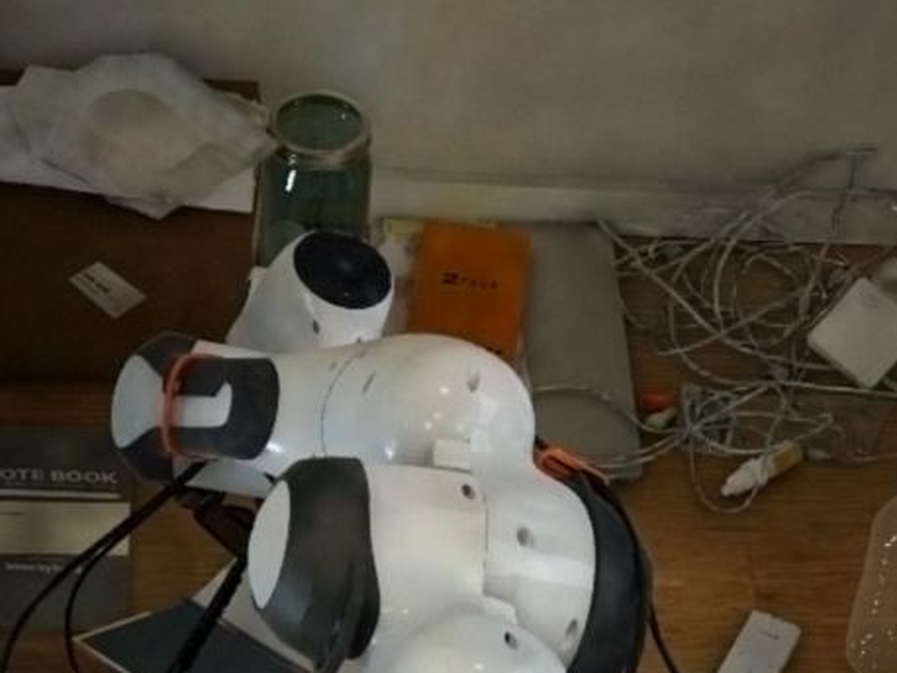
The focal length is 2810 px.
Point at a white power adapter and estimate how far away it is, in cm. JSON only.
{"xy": [862, 312], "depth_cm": 240.7}
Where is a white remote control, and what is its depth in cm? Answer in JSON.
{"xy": [778, 640], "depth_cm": 218.5}
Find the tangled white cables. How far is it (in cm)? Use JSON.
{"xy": [843, 282], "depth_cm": 249.8}
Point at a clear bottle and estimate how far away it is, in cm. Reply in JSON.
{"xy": [892, 627], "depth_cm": 213.2}
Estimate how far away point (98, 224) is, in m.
2.233
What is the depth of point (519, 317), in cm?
239.3
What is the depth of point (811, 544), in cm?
228.2
